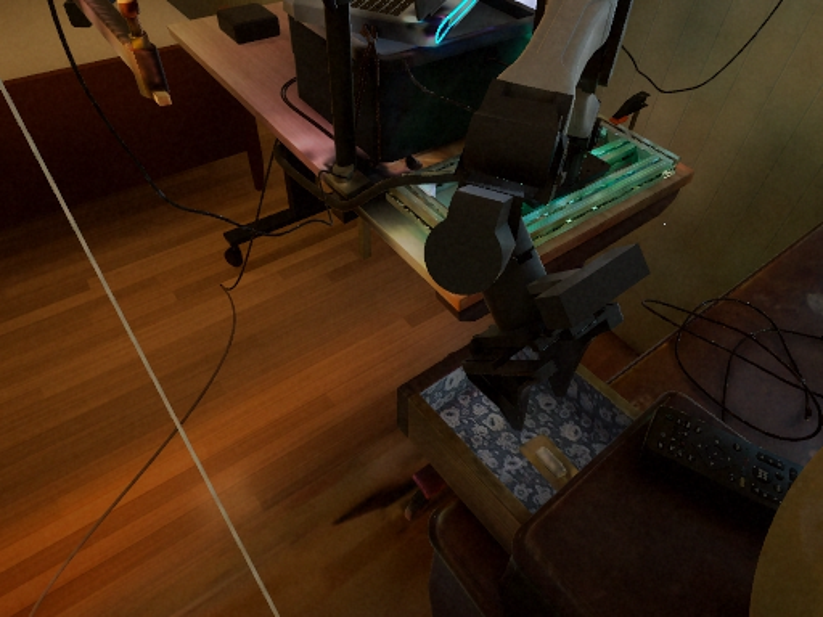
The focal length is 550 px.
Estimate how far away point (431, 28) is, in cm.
90.1
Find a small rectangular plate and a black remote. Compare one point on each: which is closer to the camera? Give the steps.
Small rectangular plate: at (552, 463), depth ≈ 55.8 cm
Black remote: at (691, 461), depth ≈ 44.3 cm
Comparison: 44.3 < 55.8
Answer: black remote
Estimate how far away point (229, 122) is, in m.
2.090
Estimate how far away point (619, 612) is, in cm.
38.8
